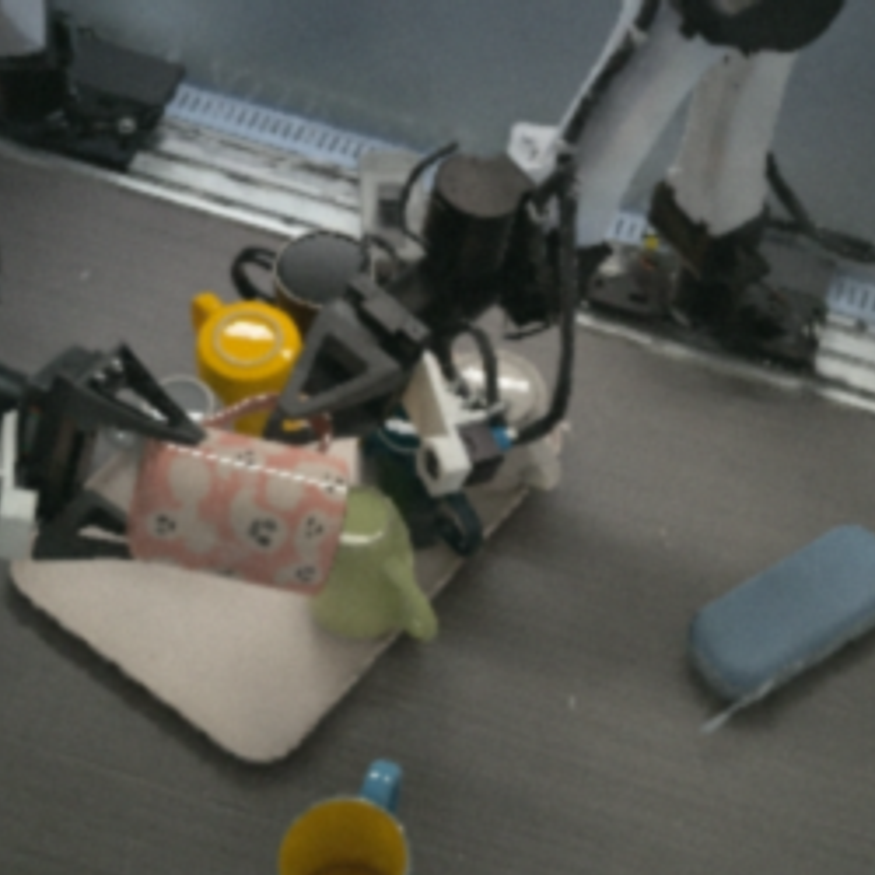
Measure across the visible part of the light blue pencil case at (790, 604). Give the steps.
True size ~ 8.0 cm
Edge pixels: (767, 567), (823, 657)
Size in pixels = sqrt((823 - 767)**2 + (657 - 567)**2) = 106 px
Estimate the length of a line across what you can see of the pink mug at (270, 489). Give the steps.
True size ~ 12.2 cm
Edge pixels: (140, 462), (346, 506)
Size in pixels = sqrt((346 - 140)**2 + (506 - 462)**2) = 211 px
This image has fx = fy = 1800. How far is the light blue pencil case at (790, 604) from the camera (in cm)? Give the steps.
Depth = focal length * true size / size in pixels = 1800 * 8.0 / 106 = 135.8 cm
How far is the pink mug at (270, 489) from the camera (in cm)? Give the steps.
Depth = focal length * true size / size in pixels = 1800 * 12.2 / 211 = 104.1 cm
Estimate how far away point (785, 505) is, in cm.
143.7
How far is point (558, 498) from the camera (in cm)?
142.6
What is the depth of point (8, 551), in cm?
100.6
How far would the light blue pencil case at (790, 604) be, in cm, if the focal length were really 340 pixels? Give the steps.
Depth = focal length * true size / size in pixels = 340 * 8.0 / 106 = 25.7 cm
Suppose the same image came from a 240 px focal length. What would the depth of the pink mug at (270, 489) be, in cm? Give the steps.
Depth = focal length * true size / size in pixels = 240 * 12.2 / 211 = 13.9 cm
